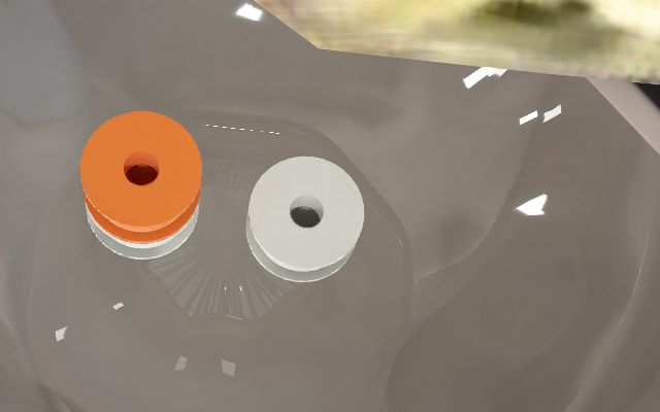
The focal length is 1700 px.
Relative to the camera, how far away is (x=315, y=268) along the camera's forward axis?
0.972ft

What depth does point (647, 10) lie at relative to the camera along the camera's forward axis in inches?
4.11

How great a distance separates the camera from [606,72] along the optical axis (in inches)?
4.13

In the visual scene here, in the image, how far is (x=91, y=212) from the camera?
29.3 cm

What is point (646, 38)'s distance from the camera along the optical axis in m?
0.105

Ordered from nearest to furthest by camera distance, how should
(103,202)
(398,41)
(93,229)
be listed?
1. (398,41)
2. (103,202)
3. (93,229)

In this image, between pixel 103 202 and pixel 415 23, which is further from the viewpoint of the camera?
pixel 103 202

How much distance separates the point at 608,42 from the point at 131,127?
0.189 metres

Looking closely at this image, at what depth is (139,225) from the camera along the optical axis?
0.928 ft

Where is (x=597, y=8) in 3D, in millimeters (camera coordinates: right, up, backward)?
(16, 12, -105)

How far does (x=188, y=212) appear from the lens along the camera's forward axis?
0.966 feet

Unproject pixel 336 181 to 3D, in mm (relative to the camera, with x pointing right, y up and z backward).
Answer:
(1, 4, -300)

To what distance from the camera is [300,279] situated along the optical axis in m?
0.305

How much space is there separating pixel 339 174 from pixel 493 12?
19.5cm

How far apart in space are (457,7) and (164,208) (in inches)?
7.19

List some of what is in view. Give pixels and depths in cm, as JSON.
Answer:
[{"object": "white bobbin", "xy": [286, 228], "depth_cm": 29.7}]

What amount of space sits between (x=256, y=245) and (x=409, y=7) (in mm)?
202
